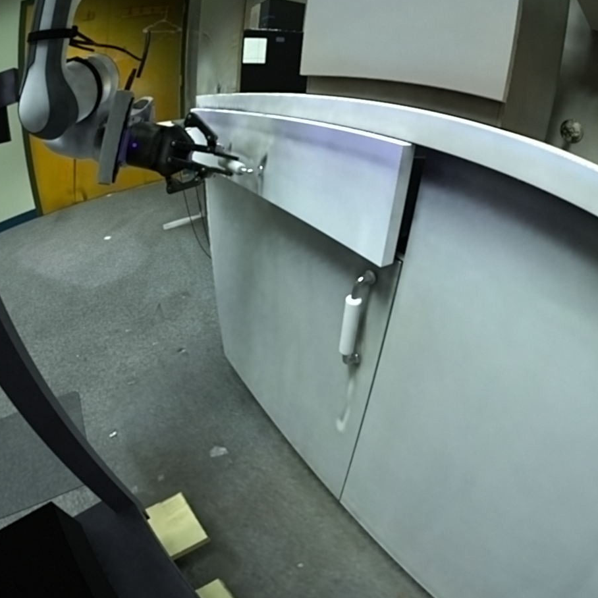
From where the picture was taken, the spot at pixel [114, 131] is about 368 millimetres away.
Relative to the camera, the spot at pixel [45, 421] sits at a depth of 298 millimetres.
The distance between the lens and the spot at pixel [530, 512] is 253 millimetres.
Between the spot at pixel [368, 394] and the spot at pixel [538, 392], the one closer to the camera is the spot at pixel [538, 392].
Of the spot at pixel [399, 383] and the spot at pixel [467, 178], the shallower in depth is the spot at pixel [467, 178].
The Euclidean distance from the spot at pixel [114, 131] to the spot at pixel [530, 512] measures 689 millimetres.
